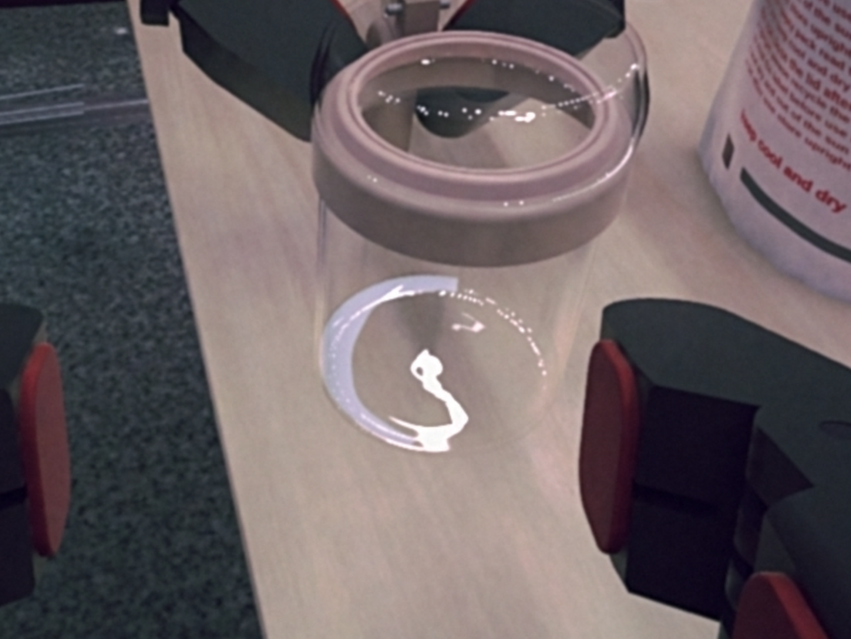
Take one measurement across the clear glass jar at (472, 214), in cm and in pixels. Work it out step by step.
Physical span ~ 7.1 cm
Edges: (319, 214), (618, 214)
Span in pixels = 618 - 319 = 299 px
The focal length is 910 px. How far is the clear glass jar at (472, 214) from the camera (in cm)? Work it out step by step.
Distance from the camera = focal length * physical span / span in pixels = 910 * 7.1 / 299 = 21.6 cm
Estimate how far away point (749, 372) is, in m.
0.143
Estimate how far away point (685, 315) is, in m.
0.170
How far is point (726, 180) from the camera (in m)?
0.342
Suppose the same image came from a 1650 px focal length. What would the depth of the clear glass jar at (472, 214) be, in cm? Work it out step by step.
Distance from the camera = focal length * physical span / span in pixels = 1650 * 7.1 / 299 = 39.2 cm
